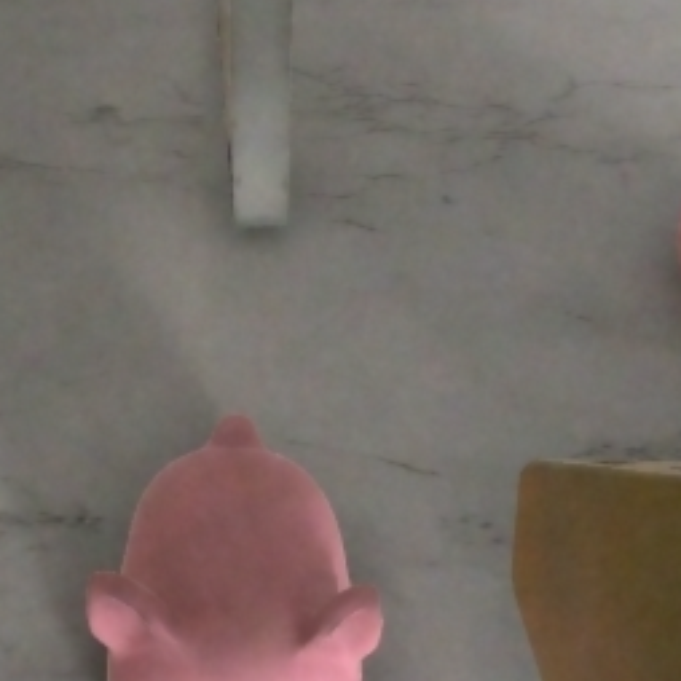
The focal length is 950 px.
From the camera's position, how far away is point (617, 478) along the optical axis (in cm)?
7.2

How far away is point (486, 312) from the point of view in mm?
190

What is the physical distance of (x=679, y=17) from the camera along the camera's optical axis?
1.019ft

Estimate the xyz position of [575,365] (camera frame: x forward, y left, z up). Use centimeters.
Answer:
(17.9, -4.3, -0.4)

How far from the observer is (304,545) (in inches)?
4.52

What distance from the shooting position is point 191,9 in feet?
0.975

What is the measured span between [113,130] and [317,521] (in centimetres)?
14.9

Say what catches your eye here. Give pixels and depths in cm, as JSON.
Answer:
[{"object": "pink toy", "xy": [215, 634], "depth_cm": 10.2}]

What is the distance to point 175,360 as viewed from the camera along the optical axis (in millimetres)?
172

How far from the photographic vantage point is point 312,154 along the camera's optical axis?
232 millimetres

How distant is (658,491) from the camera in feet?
0.217

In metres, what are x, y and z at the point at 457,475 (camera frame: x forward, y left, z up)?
(0.157, -0.019, -0.022)

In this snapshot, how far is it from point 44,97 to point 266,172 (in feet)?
0.292
